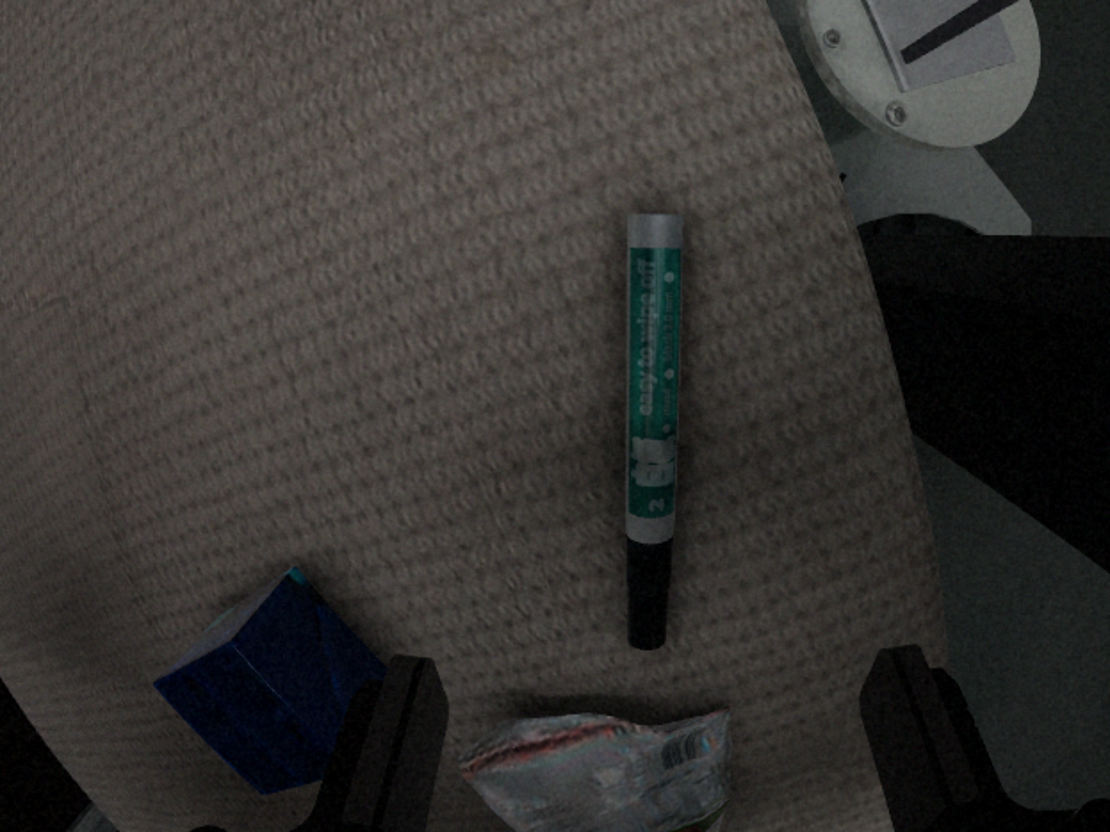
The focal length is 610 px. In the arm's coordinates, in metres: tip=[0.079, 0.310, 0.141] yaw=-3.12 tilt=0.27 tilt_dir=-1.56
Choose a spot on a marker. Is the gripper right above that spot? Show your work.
Marker: at (661, 380)
Spot straight below the gripper: (644, 509)
Error right in the image ≈ 0.005 m
Error up in the image ≈ 0.042 m
Image right, in the arm's axes = (cos(yaw), sin(yaw)) = (cos(-3.12), sin(-3.12)) = (-1.000, -0.022)
Image up, in the arm's axes = (-sin(yaw), cos(yaw)) = (0.022, -1.000)
Move = error right × image right + error up × image up = 0.005 × (-1.000, -0.022) + 0.042 × (0.022, -1.000) = (-0.004, -0.042) m
Target = tip + move = (0.079, 0.310) + (-0.004, -0.042) = (0.075, 0.268) m
Distance to move = √((-0.004)² + (-0.042)²) = 0.042 m
Lined up (within 0.02 m)? 0.042 ≥ 0.02, so no
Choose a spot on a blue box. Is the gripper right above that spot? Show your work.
Blue box: at (269, 676)
Spot straight below the gripper: (644, 509)
Error right in the image ≈ -0.122 m
Error up in the image ≈ -0.053 m
Image right, in the arm's axes = (cos(yaw), sin(yaw)) = (cos(-3.12), sin(-3.12)) = (-1.000, -0.022)
Image up, in the arm's axes = (-sin(yaw), cos(yaw)) = (0.022, -1.000)
Move = error right × image right + error up × image up = -0.122 × (-1.000, -0.022) + (-0.053) × (0.022, -1.000) = (0.121, 0.056) m
Target = tip + move = (0.079, 0.310) + (0.121, 0.056) = (0.200, 0.366) m
Distance to move = √(0.121² + 0.056²) = 0.133 m
Lined up (within 0.02 m)? 0.133 ≥ 0.02, so no
